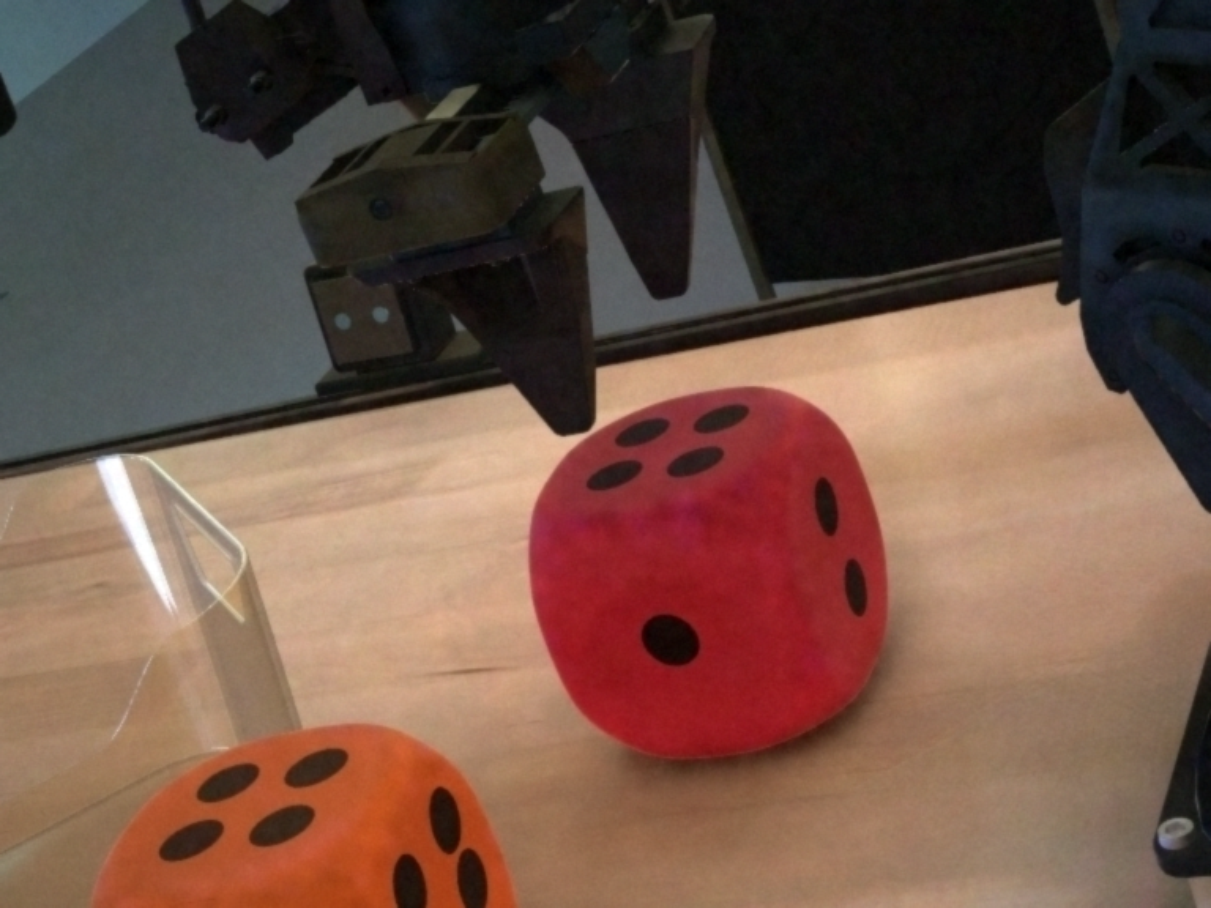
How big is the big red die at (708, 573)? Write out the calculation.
Physical size ≈ 10.7 cm
Endpoints: (665, 400), (752, 750)
Size in pixels = √((752 - 665)² + (750 - 400)²) = 361 px
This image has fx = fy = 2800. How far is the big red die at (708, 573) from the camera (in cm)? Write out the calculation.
Depth = focal length · physical size / size in pixels = 2800 · 10.7 / 361 = 83.0 cm
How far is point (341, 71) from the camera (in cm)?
73.8
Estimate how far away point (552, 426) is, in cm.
74.7
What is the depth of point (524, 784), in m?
0.823
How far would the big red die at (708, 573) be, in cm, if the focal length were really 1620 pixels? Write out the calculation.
Depth = focal length · physical size / size in pixels = 1620 · 10.7 / 361 = 48.0 cm
